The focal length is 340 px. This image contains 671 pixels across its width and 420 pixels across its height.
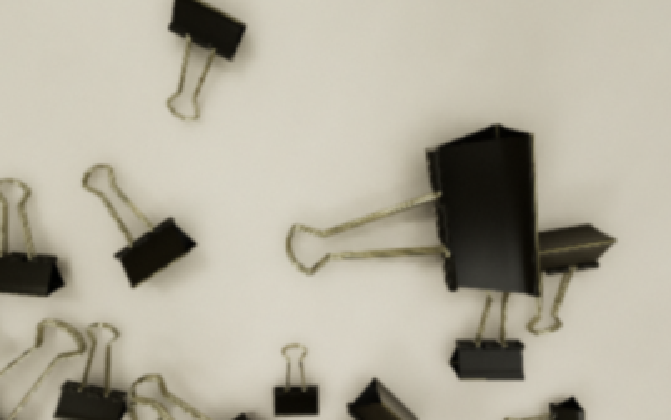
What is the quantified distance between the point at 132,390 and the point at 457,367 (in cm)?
13.5

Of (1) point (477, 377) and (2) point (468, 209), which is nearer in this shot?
(2) point (468, 209)

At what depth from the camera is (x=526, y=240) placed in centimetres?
10.7

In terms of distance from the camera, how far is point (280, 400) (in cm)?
14.1

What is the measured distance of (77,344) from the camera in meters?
0.12

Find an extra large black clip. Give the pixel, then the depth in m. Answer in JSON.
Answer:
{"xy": [498, 237], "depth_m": 0.111}

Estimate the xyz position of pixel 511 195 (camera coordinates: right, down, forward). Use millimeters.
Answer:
(50, -3, 105)

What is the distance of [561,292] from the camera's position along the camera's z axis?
0.14 metres

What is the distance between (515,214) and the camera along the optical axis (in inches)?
4.19

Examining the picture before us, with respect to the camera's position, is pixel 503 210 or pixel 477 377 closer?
pixel 503 210

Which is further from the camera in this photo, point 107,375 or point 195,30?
point 107,375

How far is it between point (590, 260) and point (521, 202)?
2.03 inches

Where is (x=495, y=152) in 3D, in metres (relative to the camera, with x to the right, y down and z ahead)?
(0.044, -0.016, 0.103)

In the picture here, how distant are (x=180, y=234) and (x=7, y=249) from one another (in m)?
0.06

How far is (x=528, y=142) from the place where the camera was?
97 mm

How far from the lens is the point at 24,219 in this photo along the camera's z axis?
110 mm

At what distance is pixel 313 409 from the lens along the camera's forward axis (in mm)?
142
